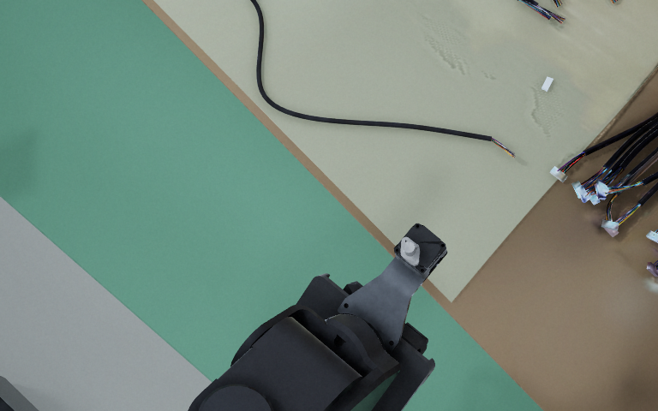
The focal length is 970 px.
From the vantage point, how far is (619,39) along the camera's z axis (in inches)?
37.27

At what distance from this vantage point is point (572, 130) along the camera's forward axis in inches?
36.01

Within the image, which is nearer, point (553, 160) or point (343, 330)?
point (343, 330)

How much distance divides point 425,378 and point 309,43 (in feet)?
1.419

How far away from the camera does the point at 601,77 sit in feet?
3.061

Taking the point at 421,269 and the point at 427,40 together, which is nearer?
the point at 421,269

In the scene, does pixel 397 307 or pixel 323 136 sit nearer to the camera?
pixel 397 307

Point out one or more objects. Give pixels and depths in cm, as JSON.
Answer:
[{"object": "black cable", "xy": [307, 117], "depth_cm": 93.2}]

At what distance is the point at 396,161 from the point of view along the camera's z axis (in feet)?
3.002

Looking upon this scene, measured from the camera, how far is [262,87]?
0.947 metres

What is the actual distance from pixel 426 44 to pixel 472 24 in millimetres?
51

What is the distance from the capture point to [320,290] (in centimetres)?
67.0

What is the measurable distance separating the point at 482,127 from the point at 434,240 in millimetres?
320

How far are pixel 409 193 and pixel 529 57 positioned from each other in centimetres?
18.4

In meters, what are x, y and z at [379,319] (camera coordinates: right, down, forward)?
(0.034, 0.076, 0.650)

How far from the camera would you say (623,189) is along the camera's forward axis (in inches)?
34.26

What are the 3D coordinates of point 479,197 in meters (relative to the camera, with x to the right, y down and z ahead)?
(0.139, -0.007, 0.896)

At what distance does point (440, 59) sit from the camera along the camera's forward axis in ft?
3.122
